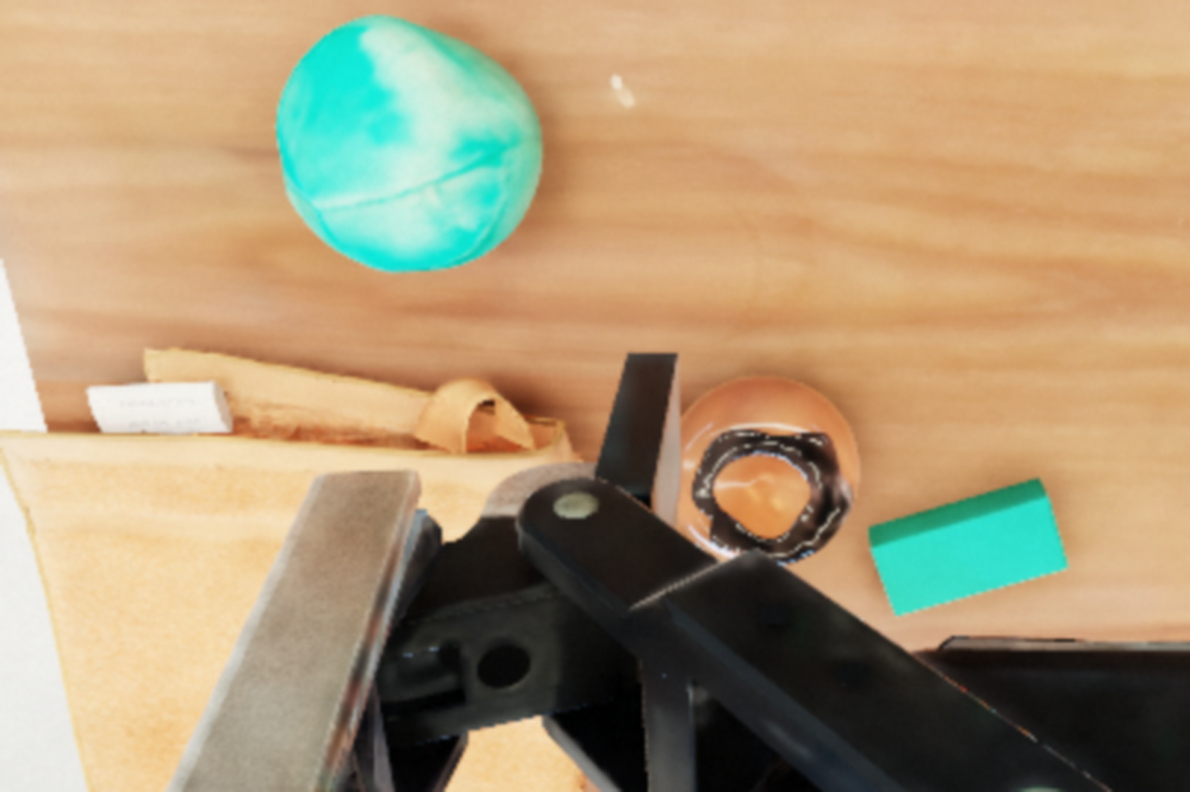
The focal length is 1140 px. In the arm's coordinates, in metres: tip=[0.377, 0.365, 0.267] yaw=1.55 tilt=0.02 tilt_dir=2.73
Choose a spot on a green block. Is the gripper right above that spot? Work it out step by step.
Green block: at (917, 546)
Going straight down, the gripper lands at: (875, 118)
Error right in the image ≈ 0.019 m
Error up in the image ≈ -0.137 m
Image right, in the arm's axes = (cos(yaw), sin(yaw)) = (cos(1.55), sin(1.55)) = (0.021, 1.000)
Image up, in the arm's axes = (-sin(yaw), cos(yaw)) = (-1.000, 0.021)
Move = error right × image right + error up × image up = 0.019 × (0.021, 1.000) + (-0.137) × (-1.000, 0.021) = (0.137, 0.016) m
New position = tip + move = (0.377, 0.365) + (0.137, 0.016) = (0.514, 0.381) m
Distance to move = √(0.137² + 0.016²) = 0.138 m
Lined up (within 0.02 m)? 0.138 ≥ 0.02, so no
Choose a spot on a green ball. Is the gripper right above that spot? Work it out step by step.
Green ball: at (443, 169)
Going straight down, the gripper lands at: (875, 118)
Error right in the image ≈ -0.108 m
Error up in the image ≈ 0.002 m
Image right, in the arm's axes = (cos(yaw), sin(yaw)) = (cos(1.55), sin(1.55)) = (0.021, 1.000)
Image up, in the arm's axes = (-sin(yaw), cos(yaw)) = (-1.000, 0.021)
Move = error right × image right + error up × image up = -0.108 × (0.021, 1.000) + 0.002 × (-1.000, 0.021) = (-0.004, -0.108) m
New position = tip + move = (0.377, 0.365) + (-0.004, -0.108) = (0.373, 0.257) m
Distance to move = √((-0.004)² + (-0.108)²) = 0.108 m
Lined up (within 0.02 m)? 0.108 ≥ 0.02, so no
